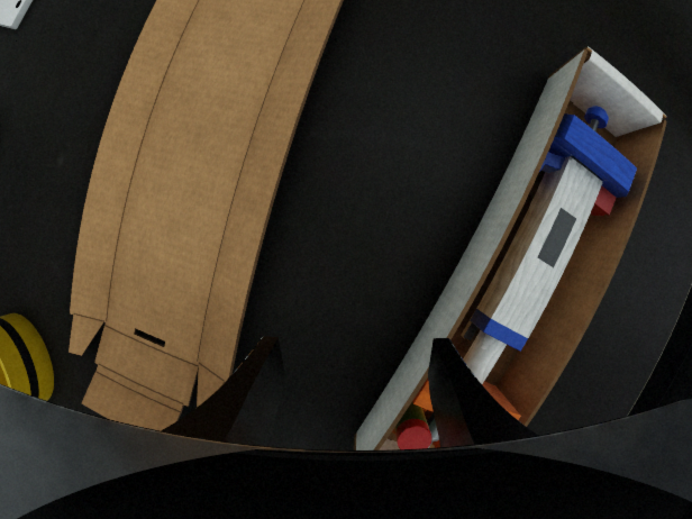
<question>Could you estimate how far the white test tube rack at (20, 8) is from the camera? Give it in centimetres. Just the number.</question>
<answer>18.9</answer>
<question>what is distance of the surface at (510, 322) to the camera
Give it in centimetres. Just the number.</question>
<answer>17.5</answer>
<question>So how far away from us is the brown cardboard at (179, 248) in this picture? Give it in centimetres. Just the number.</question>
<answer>21.1</answer>
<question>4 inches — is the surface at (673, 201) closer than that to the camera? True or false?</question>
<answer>False</answer>
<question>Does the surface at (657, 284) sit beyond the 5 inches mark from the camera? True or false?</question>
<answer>True</answer>
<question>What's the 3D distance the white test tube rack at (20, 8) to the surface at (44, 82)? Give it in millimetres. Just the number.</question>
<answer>107</answer>
